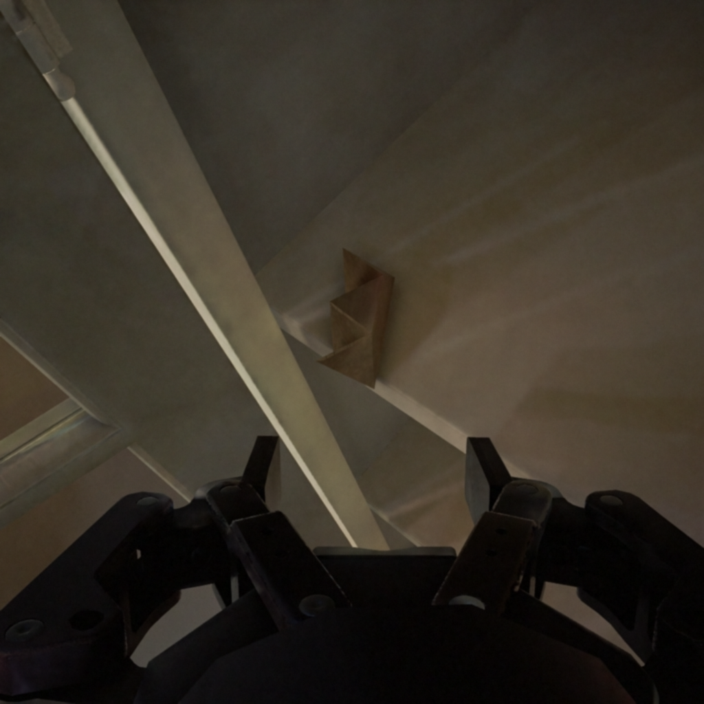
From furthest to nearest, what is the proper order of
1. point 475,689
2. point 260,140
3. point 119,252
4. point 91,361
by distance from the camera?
point 260,140, point 91,361, point 119,252, point 475,689

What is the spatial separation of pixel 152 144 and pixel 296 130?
0.317 ft

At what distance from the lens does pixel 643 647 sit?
139 millimetres

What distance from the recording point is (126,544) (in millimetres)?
139

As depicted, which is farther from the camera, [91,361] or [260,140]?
[260,140]

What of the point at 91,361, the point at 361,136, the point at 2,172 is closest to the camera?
the point at 2,172

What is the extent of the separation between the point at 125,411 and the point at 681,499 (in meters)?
0.216

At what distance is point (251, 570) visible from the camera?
12.5cm

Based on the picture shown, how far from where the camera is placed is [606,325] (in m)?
0.286

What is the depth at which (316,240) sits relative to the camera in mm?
347

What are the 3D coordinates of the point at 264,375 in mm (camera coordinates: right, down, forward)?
(-47, 12, 356)

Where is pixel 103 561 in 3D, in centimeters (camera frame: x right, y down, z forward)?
(-4.9, 4.1, 13.1)

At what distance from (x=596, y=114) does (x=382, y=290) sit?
164 mm

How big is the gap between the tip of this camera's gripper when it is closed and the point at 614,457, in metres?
0.103

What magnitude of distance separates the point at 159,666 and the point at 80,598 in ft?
0.075

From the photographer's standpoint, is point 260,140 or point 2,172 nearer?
point 2,172

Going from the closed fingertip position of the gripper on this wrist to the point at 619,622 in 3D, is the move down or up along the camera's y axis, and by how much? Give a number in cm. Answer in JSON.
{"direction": "down", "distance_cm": 2.6}

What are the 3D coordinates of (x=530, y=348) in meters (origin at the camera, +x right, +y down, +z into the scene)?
(0.077, -0.002, 0.288)

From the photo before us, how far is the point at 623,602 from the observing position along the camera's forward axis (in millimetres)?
155

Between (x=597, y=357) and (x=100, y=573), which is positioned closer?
(x=100, y=573)

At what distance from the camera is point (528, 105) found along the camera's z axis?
0.369 m

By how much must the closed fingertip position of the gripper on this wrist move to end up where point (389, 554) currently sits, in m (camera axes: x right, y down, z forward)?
(0.001, 0.008, -0.077)

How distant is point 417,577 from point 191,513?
62 mm

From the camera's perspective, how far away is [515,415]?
27.3 cm

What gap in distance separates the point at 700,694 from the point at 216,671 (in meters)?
0.082

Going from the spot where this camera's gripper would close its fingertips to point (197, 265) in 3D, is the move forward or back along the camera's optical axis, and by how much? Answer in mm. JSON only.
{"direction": "forward", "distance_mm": 66}

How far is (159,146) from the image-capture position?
0.776ft
